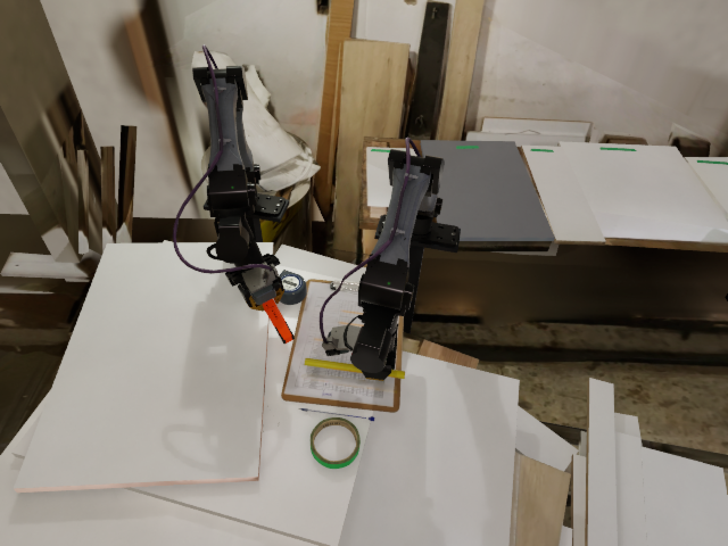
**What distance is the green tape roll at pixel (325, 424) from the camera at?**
Approx. 96.3 cm.

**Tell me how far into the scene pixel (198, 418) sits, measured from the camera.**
Approx. 95.1 cm.

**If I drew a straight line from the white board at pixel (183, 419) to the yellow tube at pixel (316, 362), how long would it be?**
Approx. 26.5 cm.

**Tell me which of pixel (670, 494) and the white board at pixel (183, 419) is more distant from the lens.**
Pixel (670, 494).

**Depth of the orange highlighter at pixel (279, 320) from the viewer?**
Approx. 104.5 cm.

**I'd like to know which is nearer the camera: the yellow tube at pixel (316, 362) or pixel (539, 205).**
The yellow tube at pixel (316, 362).

